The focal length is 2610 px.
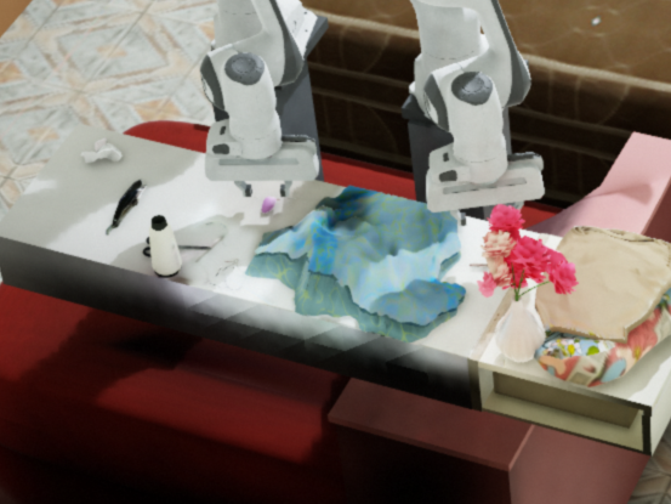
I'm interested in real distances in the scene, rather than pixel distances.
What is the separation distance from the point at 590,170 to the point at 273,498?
958 millimetres

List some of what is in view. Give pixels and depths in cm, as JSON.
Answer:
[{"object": "blue patterned cloth", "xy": [396, 294], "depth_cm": 444.4}, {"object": "white ribbed vase", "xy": [522, 333], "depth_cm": 427.6}, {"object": "white tapered cylinder", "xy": [161, 261], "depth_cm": 454.4}, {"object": "artificial flowers", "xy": [507, 242], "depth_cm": 423.5}]

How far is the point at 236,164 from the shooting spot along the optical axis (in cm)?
460.1

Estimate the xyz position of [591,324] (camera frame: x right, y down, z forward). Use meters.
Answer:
(0.420, 0.120, 4.274)

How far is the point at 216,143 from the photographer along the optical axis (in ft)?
14.93

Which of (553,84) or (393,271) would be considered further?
(553,84)

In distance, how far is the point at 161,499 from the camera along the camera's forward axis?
5152 millimetres

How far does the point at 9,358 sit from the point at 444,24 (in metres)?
1.15

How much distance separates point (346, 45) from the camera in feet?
17.59

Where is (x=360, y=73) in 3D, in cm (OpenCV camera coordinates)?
(5.3, -36.9, 539.3)

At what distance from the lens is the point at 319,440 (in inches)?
191.74

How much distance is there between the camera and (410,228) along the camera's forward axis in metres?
4.58

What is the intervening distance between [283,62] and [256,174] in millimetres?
207

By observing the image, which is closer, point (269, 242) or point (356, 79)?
point (269, 242)

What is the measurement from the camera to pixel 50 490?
530.7 centimetres

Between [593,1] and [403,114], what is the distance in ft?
2.25

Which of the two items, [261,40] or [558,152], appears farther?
[558,152]

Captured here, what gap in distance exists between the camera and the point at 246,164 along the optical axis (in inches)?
181.01
